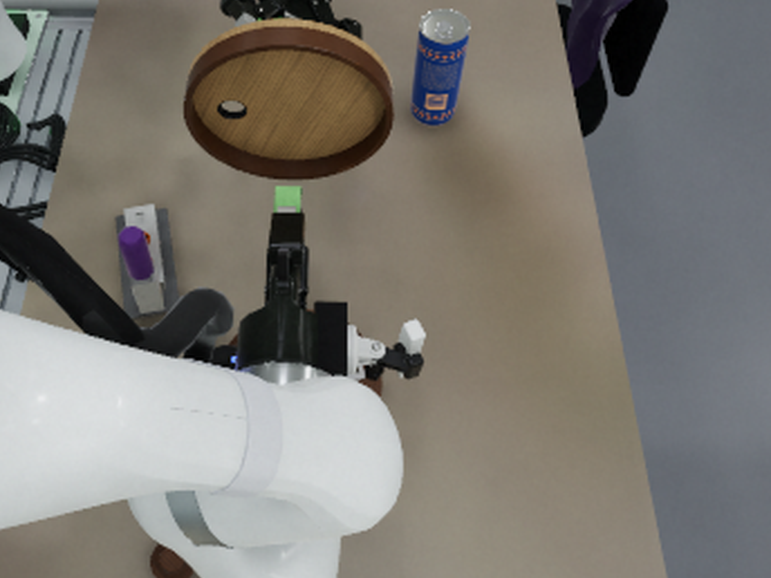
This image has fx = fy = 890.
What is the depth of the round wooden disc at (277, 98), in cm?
72.4
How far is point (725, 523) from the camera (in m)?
1.607
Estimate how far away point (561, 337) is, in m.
0.865
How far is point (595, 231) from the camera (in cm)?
93.5
